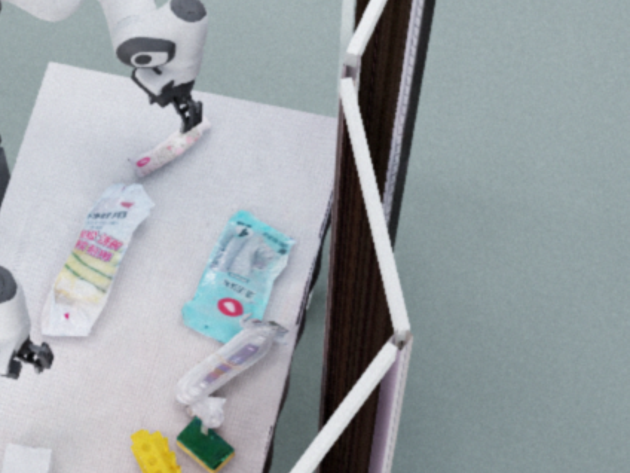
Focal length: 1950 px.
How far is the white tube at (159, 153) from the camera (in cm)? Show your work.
True span ≈ 16.2 cm
Opposite edges: (134, 169), (201, 128)
Span in pixels = √((201 − 134)² + (169 − 128)²) = 79 px
Depth = focal length × true span ÷ span in pixels = 1950 × 16.2 ÷ 79 = 399.9 cm
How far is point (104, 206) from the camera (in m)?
3.85
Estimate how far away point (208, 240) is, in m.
3.87
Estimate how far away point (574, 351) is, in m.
4.44
